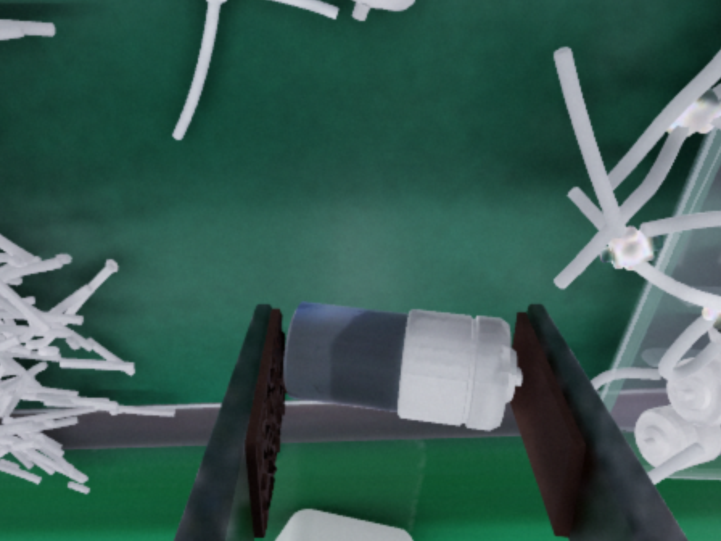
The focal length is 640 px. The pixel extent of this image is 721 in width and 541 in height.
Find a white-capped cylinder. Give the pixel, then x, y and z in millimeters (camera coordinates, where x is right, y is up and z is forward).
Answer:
(398, 358), at (9, -20, 147)

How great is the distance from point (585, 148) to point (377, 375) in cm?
9.0

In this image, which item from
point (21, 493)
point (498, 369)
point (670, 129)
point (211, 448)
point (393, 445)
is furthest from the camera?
point (21, 493)

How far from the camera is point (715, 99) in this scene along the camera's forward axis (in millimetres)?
184

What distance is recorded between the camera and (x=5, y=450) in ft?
0.916

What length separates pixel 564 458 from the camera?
123 millimetres

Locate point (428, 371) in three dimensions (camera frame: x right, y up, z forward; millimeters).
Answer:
(15, -23, 144)

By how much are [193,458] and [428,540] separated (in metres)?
0.169

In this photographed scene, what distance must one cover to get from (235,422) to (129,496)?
1.027ft

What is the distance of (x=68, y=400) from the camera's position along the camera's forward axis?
0.295 metres

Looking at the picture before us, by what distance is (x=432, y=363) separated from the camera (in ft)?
0.474

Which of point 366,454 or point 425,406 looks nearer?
point 425,406

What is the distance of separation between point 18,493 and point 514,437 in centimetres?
29.7

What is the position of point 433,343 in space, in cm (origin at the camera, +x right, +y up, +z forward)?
(1.7, -1.7, 14.6)

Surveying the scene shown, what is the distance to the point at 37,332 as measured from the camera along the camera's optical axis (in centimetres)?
25.5

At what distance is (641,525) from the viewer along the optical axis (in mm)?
99

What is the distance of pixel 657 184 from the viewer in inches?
7.27
